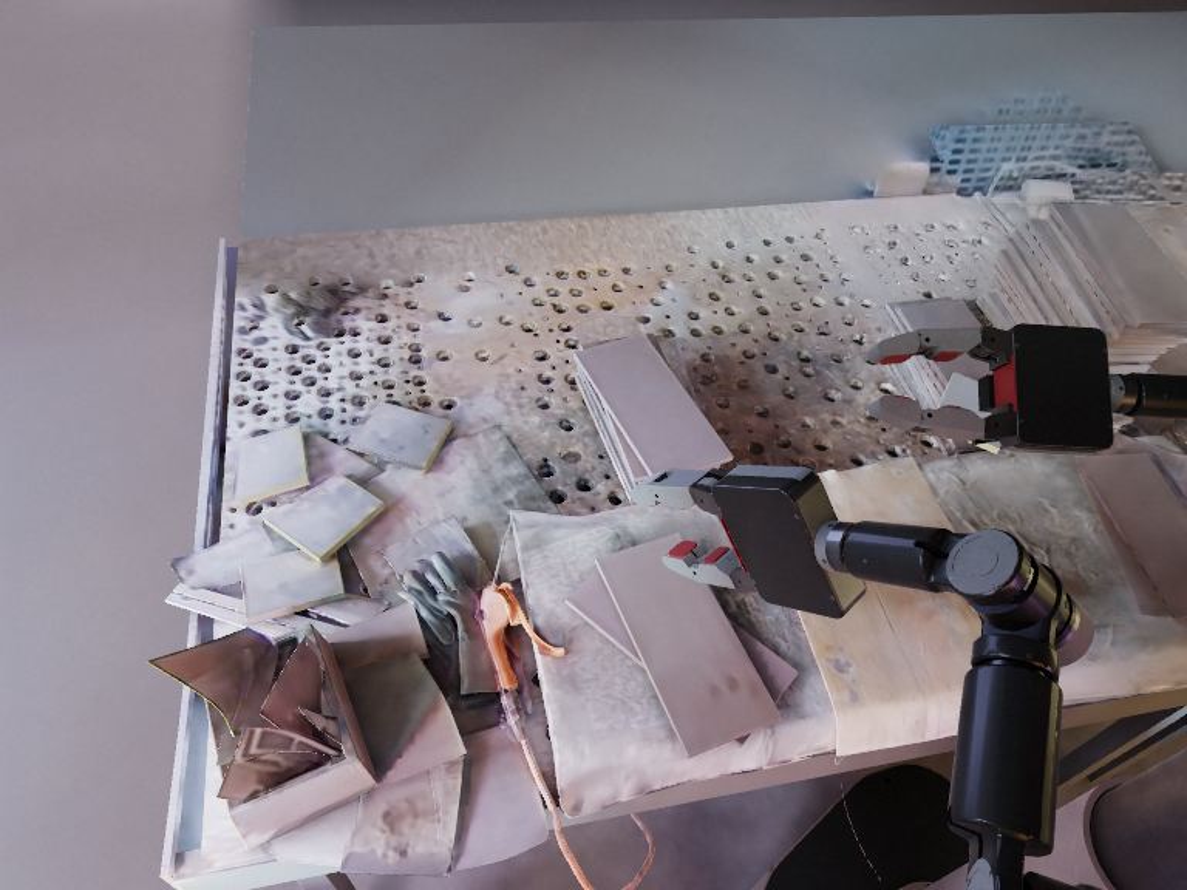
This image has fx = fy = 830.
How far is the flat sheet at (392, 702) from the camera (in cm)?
100.6
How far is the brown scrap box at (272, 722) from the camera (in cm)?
90.4
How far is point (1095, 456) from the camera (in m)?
1.265
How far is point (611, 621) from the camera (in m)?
1.031
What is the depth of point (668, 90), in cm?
203.3
